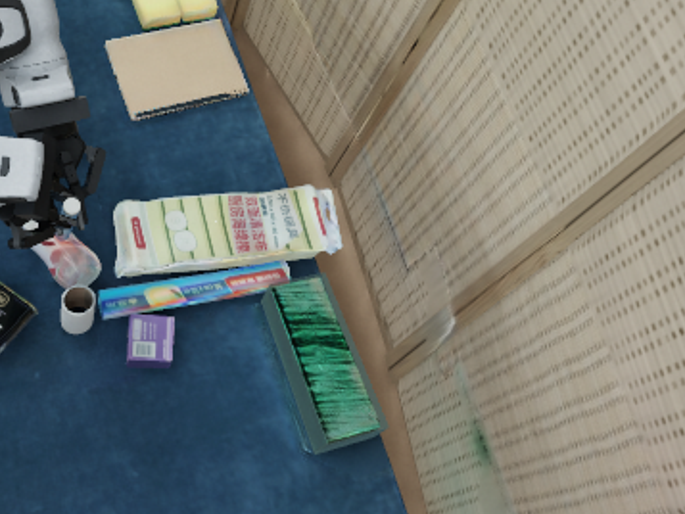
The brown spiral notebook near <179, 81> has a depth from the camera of 170 centimeters.
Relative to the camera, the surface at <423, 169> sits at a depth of 207 centimeters.
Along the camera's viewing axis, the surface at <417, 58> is 199 centimeters out.
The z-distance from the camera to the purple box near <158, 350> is 150 centimeters.
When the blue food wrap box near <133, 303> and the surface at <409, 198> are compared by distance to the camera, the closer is the blue food wrap box near <133, 303>.
